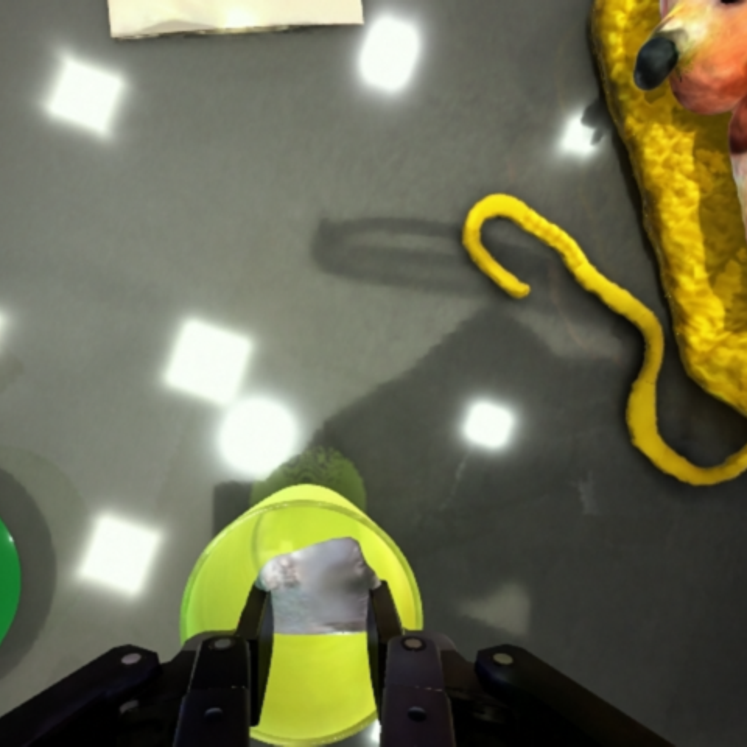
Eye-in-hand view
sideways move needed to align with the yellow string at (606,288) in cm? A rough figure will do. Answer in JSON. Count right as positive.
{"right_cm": 14}
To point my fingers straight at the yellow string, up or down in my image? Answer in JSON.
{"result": "up"}
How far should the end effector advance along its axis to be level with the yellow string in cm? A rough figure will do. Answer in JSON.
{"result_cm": 8}
